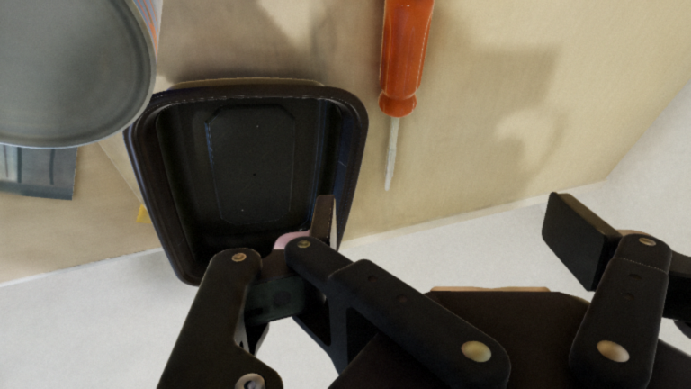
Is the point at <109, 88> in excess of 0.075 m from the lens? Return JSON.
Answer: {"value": true}
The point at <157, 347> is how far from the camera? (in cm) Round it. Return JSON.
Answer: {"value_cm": 46}
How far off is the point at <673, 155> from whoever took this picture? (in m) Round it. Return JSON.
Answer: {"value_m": 0.41}
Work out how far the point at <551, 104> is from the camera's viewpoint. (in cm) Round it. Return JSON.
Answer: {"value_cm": 35}
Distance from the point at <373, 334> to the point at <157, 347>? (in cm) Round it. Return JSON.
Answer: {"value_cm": 46}
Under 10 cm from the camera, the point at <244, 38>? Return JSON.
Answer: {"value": false}
